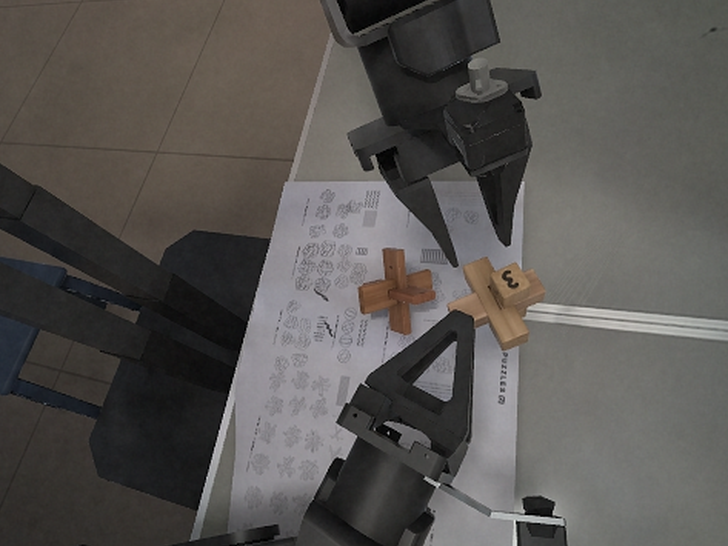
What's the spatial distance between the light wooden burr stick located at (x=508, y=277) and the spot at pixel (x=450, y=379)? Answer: about 210 millimeters
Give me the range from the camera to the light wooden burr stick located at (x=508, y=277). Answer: about 312 millimeters
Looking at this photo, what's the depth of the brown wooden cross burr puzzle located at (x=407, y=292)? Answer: about 476 millimeters
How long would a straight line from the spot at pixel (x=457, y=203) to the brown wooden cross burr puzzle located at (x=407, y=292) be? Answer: about 151 millimeters
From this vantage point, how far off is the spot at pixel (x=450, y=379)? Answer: about 494 millimeters
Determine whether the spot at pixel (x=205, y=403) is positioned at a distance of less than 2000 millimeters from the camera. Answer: yes
